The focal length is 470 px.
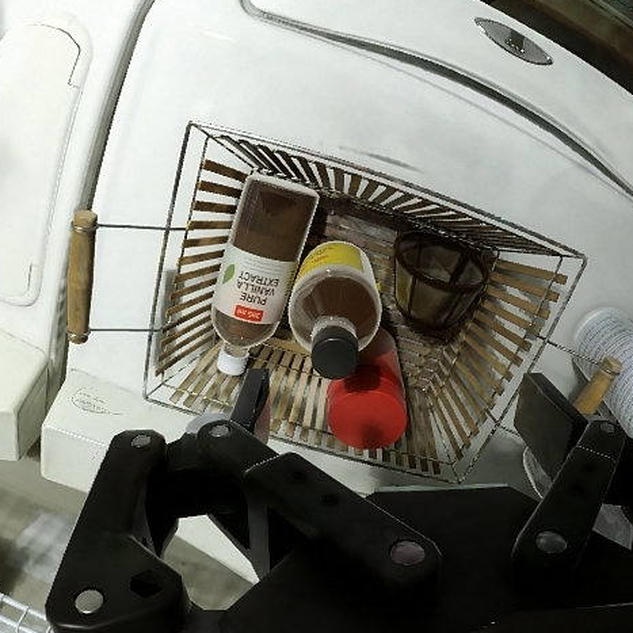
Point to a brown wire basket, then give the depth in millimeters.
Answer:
(588,404), 360 millimeters

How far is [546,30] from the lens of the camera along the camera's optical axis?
3.532 feet

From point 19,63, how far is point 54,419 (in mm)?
394

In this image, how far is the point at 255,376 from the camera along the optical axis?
144 millimetres

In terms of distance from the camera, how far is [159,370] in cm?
41.8

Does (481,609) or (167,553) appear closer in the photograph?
(481,609)

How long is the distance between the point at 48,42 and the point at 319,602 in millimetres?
505

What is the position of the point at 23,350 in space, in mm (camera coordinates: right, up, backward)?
(-361, -38, -508)

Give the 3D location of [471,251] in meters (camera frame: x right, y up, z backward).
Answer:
(0.143, 0.061, -0.421)

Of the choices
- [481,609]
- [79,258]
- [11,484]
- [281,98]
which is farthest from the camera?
[11,484]

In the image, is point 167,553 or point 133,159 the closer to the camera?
point 133,159

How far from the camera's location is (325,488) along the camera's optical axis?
8.3 centimetres

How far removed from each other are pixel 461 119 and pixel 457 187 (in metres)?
0.064

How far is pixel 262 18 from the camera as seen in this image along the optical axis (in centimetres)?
38.1

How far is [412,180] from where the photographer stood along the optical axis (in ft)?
1.385

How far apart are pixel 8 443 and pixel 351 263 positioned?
1.526 feet

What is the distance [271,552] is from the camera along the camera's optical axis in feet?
0.298

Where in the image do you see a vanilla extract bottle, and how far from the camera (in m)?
[240,321], 0.407 m

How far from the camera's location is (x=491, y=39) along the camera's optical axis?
0.404m
